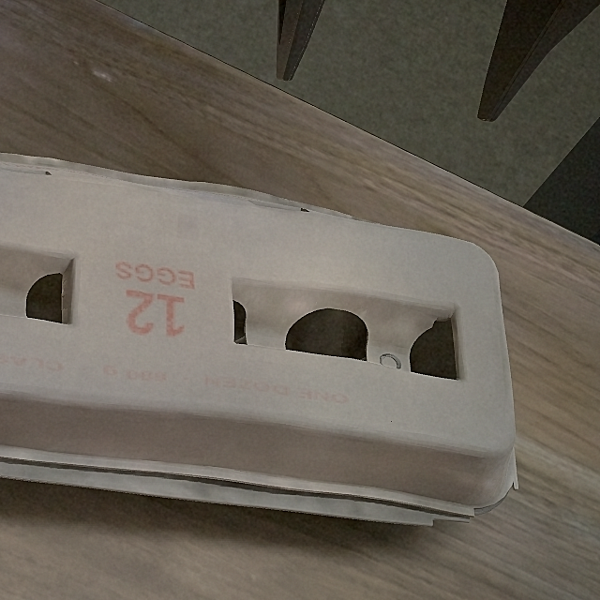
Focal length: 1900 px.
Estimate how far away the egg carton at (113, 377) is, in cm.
67.9
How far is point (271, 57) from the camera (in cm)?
196.3
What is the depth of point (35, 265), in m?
0.665
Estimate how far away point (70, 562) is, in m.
0.684
